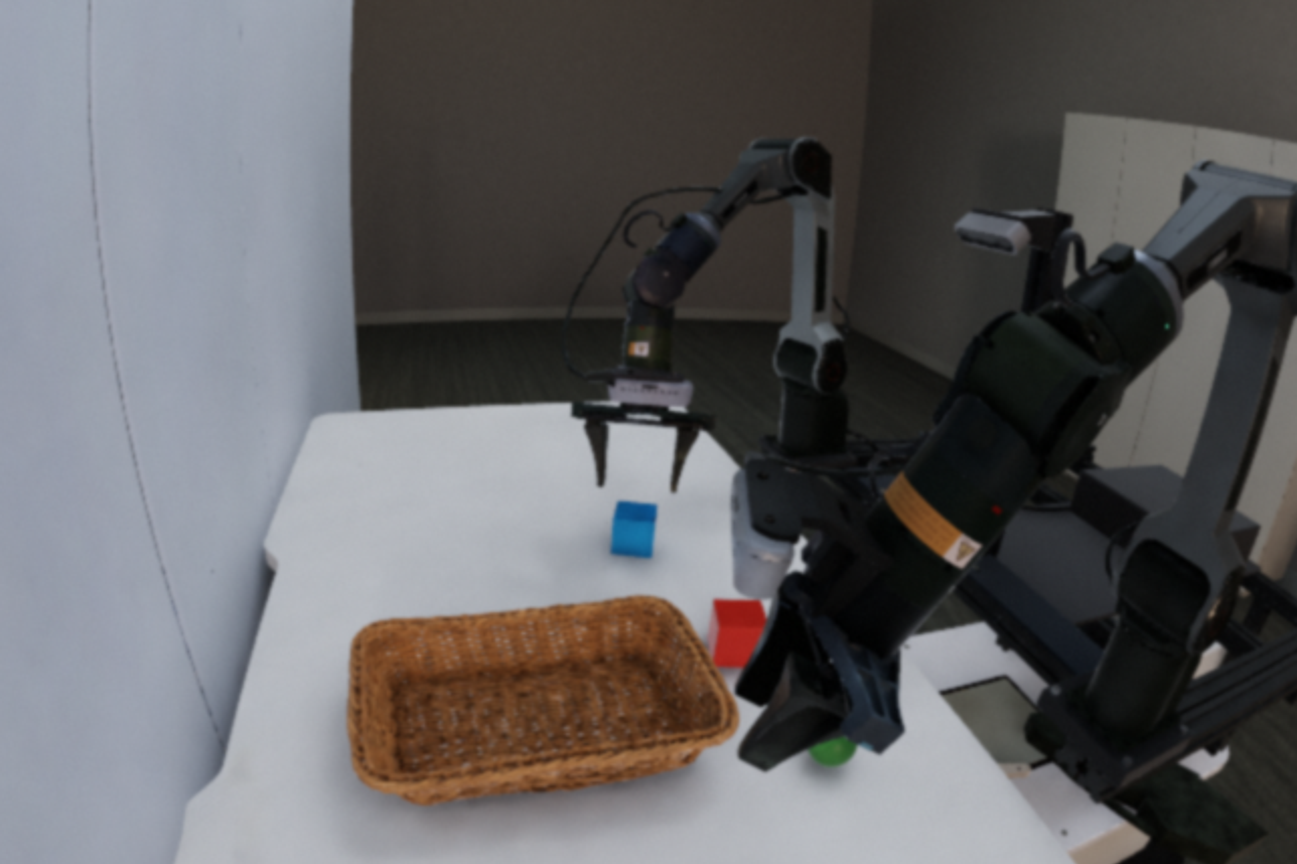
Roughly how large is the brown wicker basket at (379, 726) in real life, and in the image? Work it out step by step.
Physical size ≈ 30.0 cm
Opposite edges: (346, 718), (724, 681)
Size in pixels = √((724 − 346)² + (718 − 681)²) = 380 px
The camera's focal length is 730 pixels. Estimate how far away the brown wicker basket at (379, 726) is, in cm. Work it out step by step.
Distance = focal length × physical size ÷ size in pixels = 730 × 30.0 ÷ 380 = 57.6 cm
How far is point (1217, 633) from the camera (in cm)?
40.0
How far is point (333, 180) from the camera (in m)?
1.51
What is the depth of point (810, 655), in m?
0.40
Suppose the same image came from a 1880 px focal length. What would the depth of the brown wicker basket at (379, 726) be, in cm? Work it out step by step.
Distance = focal length × physical size ÷ size in pixels = 1880 × 30.0 ÷ 380 = 148.4 cm
